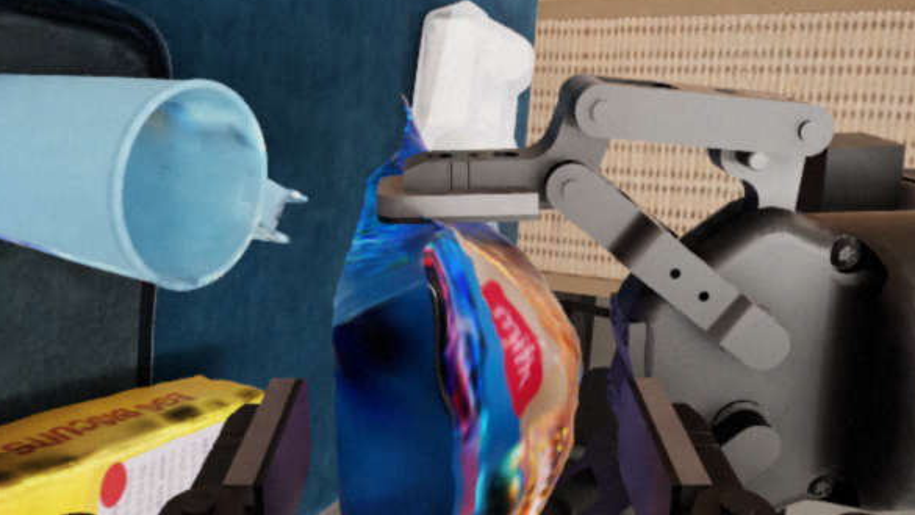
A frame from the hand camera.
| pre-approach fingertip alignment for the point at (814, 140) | Right by 0.079 m / up by 0.055 m. |
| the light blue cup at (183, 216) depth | 0.319 m. |
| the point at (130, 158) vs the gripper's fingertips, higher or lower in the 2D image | Higher. |
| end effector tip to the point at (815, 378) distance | 0.091 m. |
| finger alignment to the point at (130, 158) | Left by 0.143 m / up by 0.013 m. |
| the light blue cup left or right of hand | Left. |
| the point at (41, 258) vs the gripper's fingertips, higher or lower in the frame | Higher. |
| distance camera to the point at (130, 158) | 0.335 m. |
